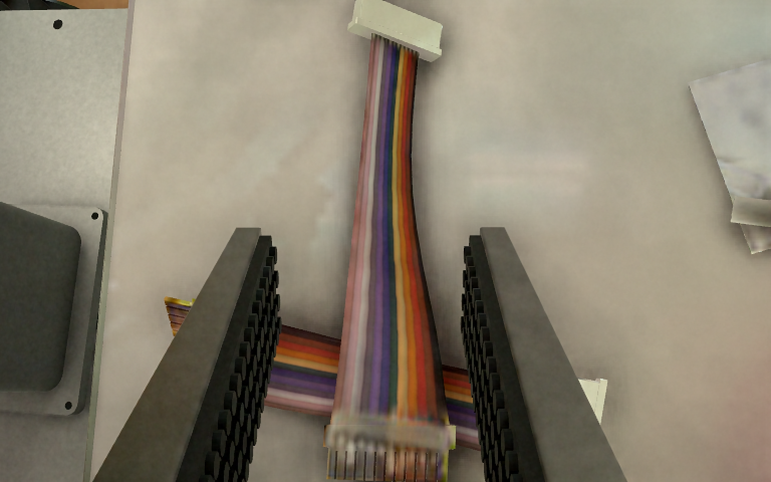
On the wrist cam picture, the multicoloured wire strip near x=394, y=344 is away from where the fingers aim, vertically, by 2 cm down.
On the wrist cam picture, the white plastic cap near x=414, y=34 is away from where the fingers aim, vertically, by 3 cm up.
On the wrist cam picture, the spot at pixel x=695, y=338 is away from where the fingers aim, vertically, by 2 cm down.
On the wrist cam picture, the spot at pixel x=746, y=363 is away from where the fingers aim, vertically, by 2 cm down.
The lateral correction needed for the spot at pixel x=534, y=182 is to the right.
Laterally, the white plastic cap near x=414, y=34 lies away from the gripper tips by 1 cm right.
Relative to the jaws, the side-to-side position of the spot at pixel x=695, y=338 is 7 cm right.
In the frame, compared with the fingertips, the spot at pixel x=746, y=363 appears lower.
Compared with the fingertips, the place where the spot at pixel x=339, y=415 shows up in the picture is lower.
